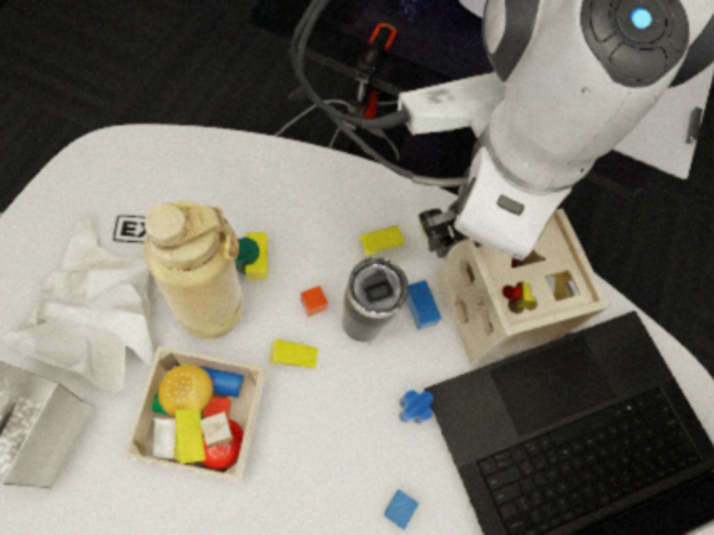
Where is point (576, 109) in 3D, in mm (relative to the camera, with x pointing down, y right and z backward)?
(-99, 137, -362)

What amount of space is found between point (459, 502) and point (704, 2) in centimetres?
58.9

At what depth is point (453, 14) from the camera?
0.842 meters

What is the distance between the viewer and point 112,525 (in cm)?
66.5

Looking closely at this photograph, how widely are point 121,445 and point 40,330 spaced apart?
0.561 feet

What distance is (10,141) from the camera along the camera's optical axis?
5.308 feet

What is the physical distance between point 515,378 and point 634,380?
0.170m

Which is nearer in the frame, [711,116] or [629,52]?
[629,52]

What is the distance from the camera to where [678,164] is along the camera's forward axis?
78.3cm

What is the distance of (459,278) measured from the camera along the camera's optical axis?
2.504ft

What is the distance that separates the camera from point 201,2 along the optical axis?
6.250 ft

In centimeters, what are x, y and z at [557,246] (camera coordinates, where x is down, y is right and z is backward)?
(-2.7, 25.6, -73.4)

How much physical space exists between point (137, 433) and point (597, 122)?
58.1cm

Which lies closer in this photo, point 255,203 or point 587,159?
point 587,159

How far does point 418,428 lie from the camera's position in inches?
29.65

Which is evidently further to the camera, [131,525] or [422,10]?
[422,10]

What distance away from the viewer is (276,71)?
183.0 cm
